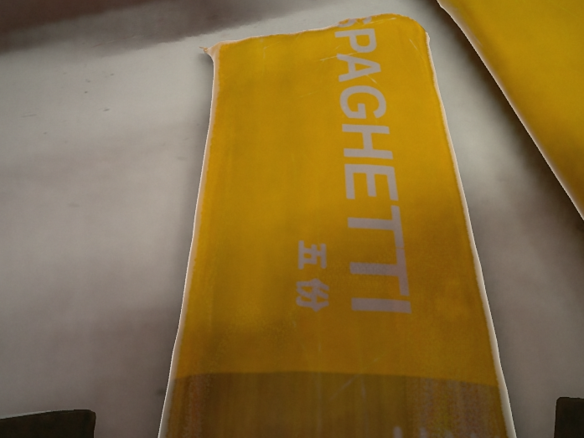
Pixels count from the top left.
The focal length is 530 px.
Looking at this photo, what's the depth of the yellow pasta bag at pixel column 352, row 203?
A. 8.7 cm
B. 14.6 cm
B
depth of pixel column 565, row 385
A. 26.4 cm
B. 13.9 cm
B
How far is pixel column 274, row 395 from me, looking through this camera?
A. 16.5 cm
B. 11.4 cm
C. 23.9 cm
B
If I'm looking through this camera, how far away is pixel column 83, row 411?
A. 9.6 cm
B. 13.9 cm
A
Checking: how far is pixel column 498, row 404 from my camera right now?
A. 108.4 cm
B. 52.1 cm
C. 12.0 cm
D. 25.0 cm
C
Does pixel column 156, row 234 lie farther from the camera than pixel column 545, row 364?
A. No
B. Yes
B
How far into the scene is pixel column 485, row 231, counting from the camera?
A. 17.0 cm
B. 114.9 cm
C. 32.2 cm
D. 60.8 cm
A
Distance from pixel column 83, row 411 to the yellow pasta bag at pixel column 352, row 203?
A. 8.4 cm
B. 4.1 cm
A
